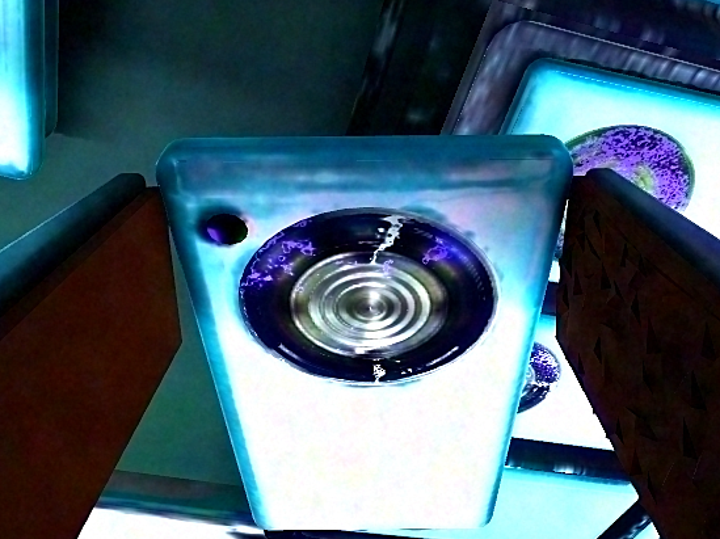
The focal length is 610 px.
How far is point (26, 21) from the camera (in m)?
0.103
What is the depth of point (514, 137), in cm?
8.1
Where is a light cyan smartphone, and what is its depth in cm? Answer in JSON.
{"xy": [425, 318], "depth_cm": 9.5}
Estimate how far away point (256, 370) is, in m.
0.103
